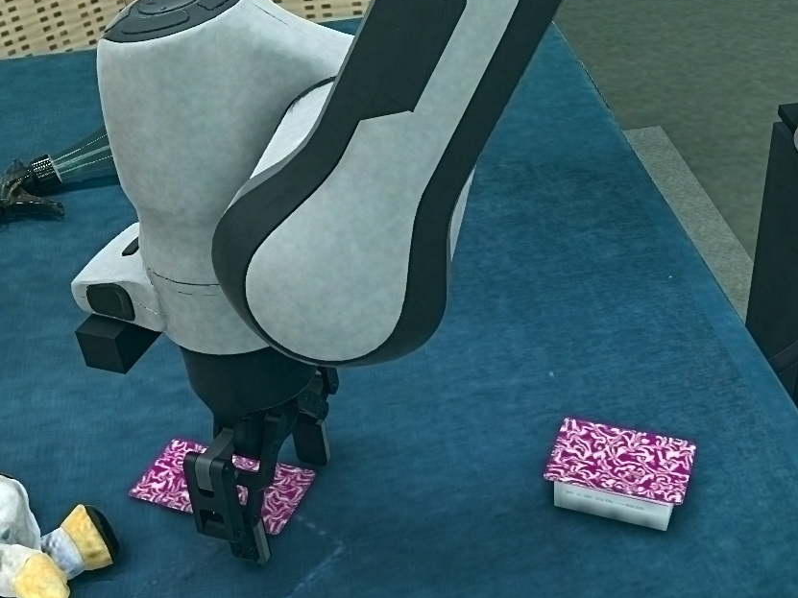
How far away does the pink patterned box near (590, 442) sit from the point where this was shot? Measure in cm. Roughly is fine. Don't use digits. seventy-two centimetres
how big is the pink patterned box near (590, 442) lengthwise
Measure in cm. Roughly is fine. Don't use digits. nine centimetres
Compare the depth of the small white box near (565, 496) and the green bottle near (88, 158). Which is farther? the green bottle
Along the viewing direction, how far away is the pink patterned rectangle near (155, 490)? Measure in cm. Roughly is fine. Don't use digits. seventy-three centimetres
